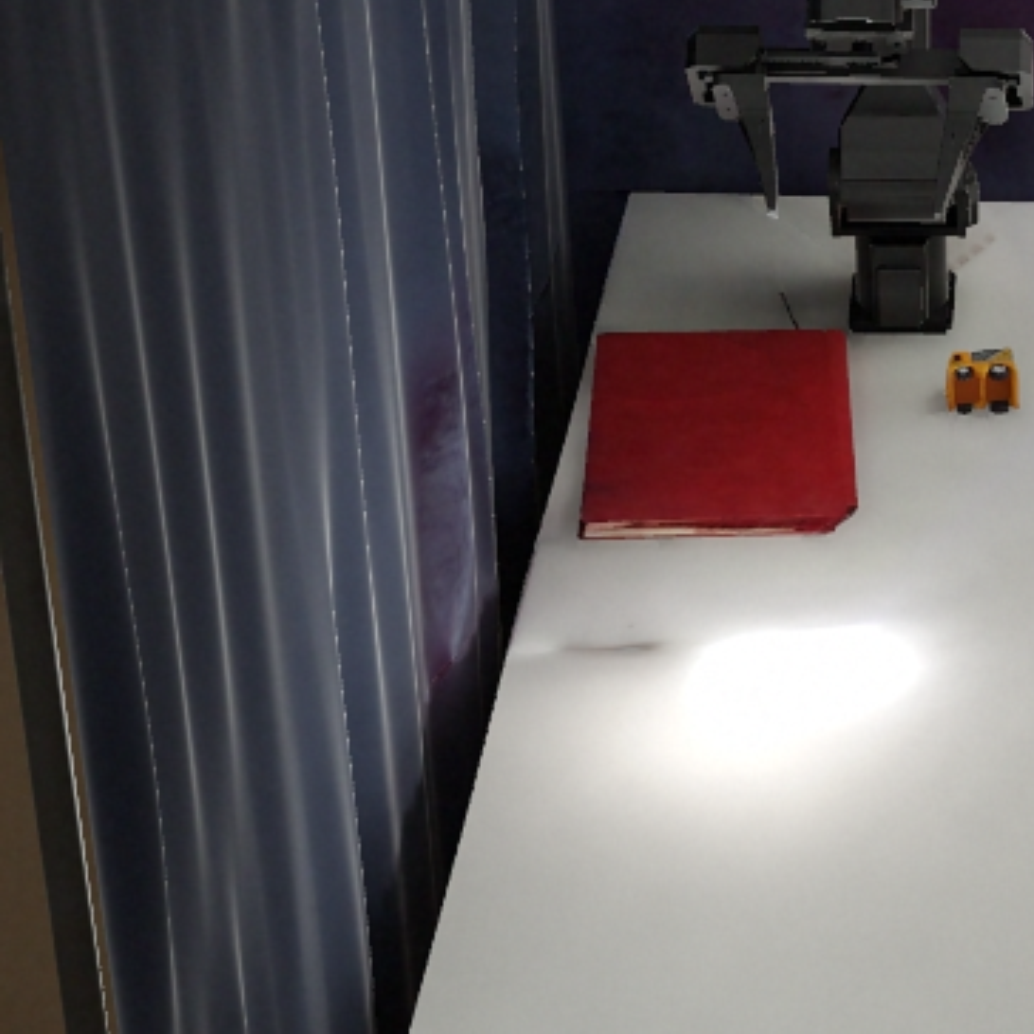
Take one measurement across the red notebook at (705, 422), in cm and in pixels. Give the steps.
True size ≈ 15.9 cm
Endpoints: (588, 425), (852, 420)
Apparent size = √((852 - 588)² + (425 - 420)²) = 264 px
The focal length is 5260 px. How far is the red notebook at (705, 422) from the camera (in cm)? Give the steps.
Distance from the camera = focal length × true size / apparent size = 5260 × 15.9 / 264 = 316.8 cm
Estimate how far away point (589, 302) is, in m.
3.520
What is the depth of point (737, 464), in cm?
312.4
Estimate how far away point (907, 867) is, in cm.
281.1
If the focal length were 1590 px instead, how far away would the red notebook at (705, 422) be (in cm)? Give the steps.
Distance from the camera = focal length × true size / apparent size = 1590 × 15.9 / 264 = 95.8 cm
